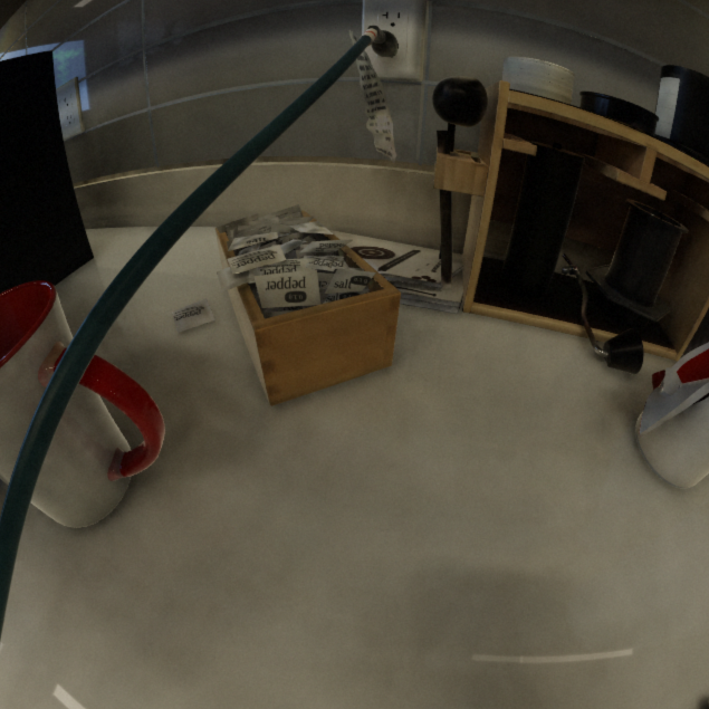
Query: Estimate, in the real 3D scene, the distance from the point at column 457, row 122 to the cable at column 90, row 335.
Result: 0.257 metres
Query: How far is it from the point at column 230, row 462 over to the point at column 564, row 219?
Result: 0.318 metres
Query: Camera distance of the cable at column 90, row 335?
Result: 0.077 metres
Query: What's the front-to-back distance from the point at column 564, row 219 to the point at column 384, row 256, relative to the camera?
Result: 0.090 metres
Query: distance from camera to the point at column 35, row 434?
Result: 0.063 metres
Query: The point at column 580, row 394 is how far from the camera?
Result: 0.225 metres
Query: If I drew a straight line from the point at column 580, row 394 to the point at column 214, row 398, how long would it be?
Result: 0.266 metres
Query: Tell me the distance between the camera and the point at column 457, row 122.
Result: 0.207 metres
